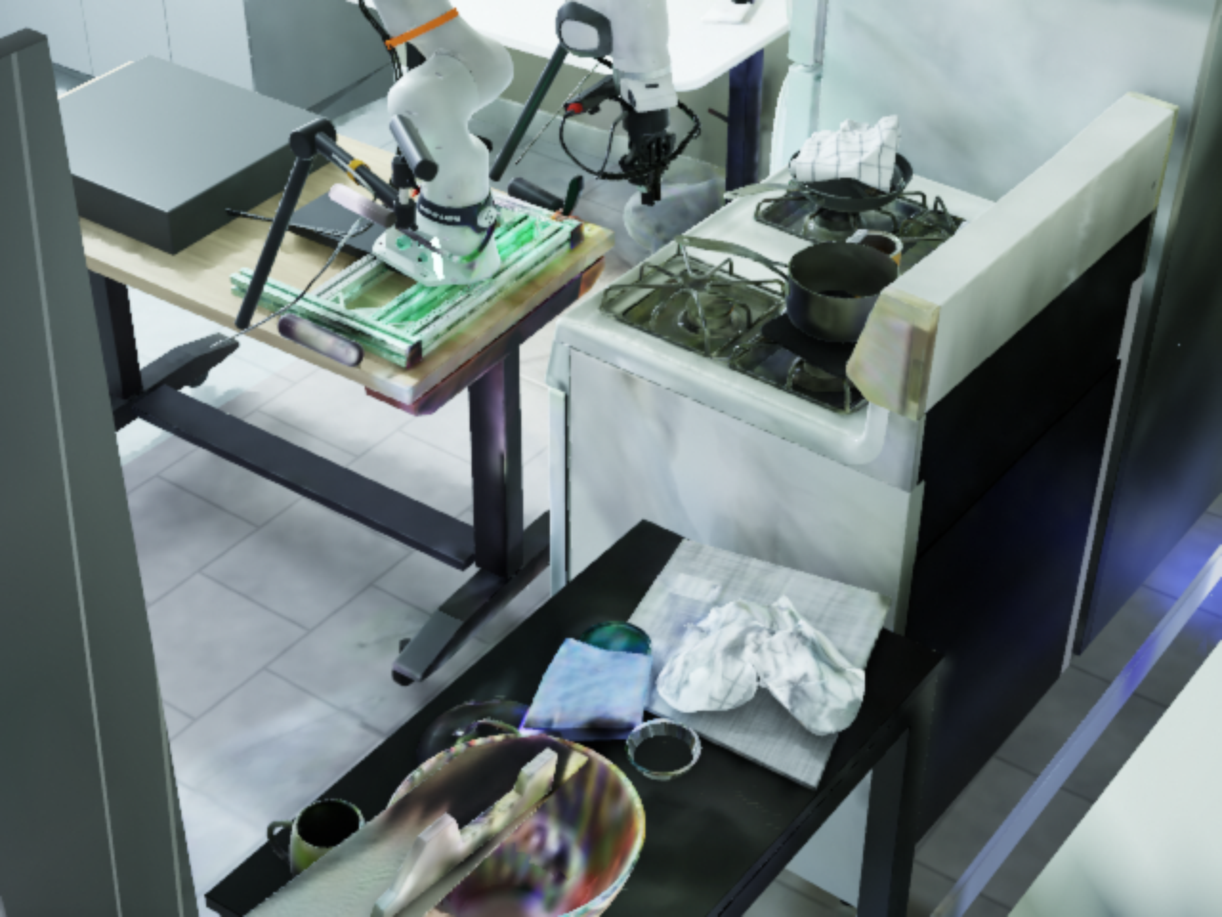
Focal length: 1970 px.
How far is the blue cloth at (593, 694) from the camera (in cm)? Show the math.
Physical size ≈ 13.9 cm
Endpoints: (540, 683), (643, 705)
Size in the image = √((643 - 540)² + (705 - 683)²) = 105 px
Distance from the camera = focal length × physical size / size in the image = 1970 × 13.9 / 105 = 260.8 cm
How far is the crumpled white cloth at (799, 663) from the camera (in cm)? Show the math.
Physical size ≈ 23.3 cm
Endpoints: (691, 645), (864, 675)
Size in the image = √((864 - 691)² + (675 - 645)²) = 176 px
Distance from the camera = focal length × physical size / size in the image = 1970 × 23.3 / 176 = 260.8 cm
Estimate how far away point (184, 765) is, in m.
3.53
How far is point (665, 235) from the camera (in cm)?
481.9
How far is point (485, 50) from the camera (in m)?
3.21
